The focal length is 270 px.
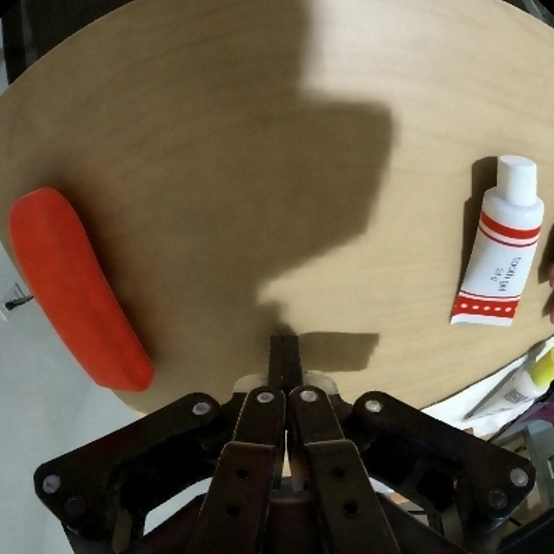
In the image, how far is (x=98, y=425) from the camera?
718 millimetres

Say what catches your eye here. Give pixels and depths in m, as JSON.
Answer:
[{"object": "white tube", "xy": [517, 384], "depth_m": 0.137}]

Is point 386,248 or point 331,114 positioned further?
point 386,248

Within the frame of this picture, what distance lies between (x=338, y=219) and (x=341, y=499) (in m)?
0.078

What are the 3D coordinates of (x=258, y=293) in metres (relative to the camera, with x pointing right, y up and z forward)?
(-0.007, -0.006, 0.105)

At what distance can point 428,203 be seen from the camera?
0.263ft

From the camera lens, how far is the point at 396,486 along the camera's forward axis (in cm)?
5.7

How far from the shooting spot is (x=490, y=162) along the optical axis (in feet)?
0.223

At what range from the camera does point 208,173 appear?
77 mm

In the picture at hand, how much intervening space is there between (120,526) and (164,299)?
0.289ft

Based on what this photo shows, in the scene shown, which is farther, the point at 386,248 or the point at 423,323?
the point at 423,323

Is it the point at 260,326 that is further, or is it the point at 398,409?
the point at 260,326

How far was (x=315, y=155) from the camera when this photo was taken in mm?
73

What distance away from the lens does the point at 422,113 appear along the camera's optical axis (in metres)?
0.062

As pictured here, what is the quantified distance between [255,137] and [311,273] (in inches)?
2.05

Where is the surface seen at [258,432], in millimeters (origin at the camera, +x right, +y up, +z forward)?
(-5, -38, 58)

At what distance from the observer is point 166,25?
0.156ft

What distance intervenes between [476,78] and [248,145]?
7.9cm
